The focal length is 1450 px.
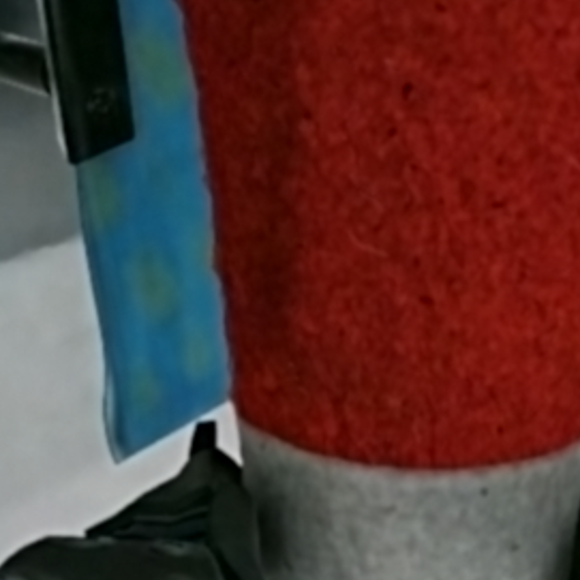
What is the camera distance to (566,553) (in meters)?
0.175

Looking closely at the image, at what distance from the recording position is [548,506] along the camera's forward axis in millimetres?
166

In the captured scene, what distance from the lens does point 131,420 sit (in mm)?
295

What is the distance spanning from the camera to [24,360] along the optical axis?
356mm

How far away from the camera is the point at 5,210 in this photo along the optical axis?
1.102ft

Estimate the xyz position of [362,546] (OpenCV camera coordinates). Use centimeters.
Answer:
(0.8, 2.9, 16.2)

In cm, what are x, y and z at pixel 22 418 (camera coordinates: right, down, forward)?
(-6.8, 3.3, 36.3)

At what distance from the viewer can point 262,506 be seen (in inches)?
6.72

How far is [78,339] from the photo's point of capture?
1.190ft

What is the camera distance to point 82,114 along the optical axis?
259 millimetres

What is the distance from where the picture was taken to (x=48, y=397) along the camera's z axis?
1.197 ft
